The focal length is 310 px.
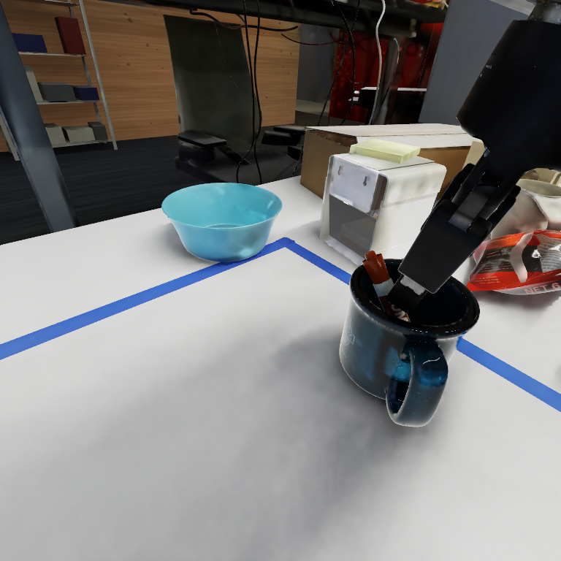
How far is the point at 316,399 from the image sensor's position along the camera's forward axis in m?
0.278

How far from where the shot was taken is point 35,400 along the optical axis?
264 mm

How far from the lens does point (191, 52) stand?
53.19 inches

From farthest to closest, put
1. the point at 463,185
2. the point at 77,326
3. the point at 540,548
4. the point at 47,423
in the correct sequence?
1. the point at 77,326
2. the point at 47,423
3. the point at 540,548
4. the point at 463,185

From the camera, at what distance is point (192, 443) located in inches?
9.50

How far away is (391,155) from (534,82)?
29.3 centimetres

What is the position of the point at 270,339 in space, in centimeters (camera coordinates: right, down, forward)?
(-1.1, 6.3, 33.5)

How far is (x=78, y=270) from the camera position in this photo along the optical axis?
42.1 centimetres

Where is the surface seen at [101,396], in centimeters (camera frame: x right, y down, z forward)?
(-15.5, 10.0, 27.0)

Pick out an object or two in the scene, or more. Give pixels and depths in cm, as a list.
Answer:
- blue bowl (203, 210): 53.0 cm

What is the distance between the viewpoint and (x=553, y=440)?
25.8 cm

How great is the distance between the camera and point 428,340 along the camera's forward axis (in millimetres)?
228

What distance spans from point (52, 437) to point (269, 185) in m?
0.632

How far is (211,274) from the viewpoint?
16.90 inches

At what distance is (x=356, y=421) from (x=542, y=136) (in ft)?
0.744

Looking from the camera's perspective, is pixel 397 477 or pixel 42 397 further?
pixel 42 397

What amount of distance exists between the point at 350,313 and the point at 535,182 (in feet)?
1.555

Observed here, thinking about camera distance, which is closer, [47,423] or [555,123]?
[555,123]
